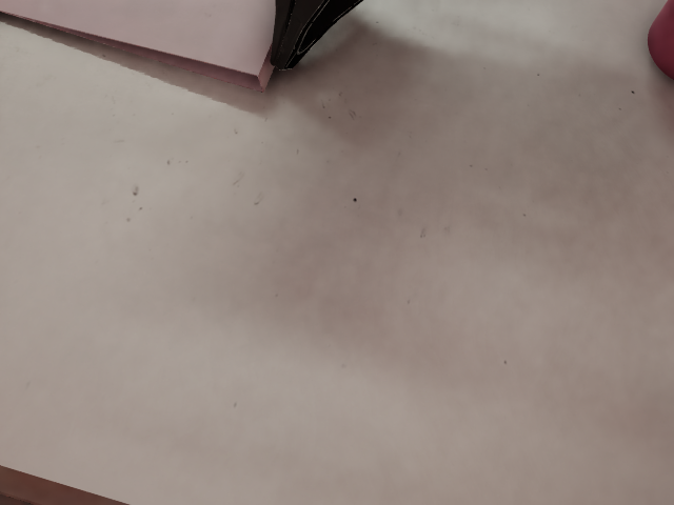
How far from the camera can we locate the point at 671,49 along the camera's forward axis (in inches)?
16.70

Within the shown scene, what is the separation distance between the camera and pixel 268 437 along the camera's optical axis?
1.215 feet

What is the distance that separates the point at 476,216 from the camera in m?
0.41

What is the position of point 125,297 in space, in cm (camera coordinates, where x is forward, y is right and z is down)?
(39.2, -11.3, 2.4)

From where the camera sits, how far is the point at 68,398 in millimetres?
375

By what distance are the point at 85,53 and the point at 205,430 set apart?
238 mm

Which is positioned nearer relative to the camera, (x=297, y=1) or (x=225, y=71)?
(x=297, y=1)

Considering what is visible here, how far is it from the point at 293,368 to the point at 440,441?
84mm

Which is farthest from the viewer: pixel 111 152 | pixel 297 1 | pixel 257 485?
pixel 111 152

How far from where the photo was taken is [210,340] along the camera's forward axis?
15.18 inches

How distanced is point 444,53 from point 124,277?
230 millimetres

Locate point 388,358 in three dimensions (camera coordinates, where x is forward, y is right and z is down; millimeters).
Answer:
(384, 27, 56)

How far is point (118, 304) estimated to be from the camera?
39.1cm

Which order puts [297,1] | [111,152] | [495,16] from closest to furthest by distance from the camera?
1. [297,1]
2. [111,152]
3. [495,16]

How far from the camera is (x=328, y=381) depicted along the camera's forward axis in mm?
380

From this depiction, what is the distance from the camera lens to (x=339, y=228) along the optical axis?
0.41 m

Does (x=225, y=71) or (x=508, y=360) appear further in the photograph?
(x=225, y=71)

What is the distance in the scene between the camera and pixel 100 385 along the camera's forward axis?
37.7 cm

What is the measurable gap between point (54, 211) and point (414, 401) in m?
0.22

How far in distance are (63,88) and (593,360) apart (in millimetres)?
338

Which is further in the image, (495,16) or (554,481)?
(495,16)

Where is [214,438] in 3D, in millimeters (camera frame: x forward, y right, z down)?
(370, -62, 94)
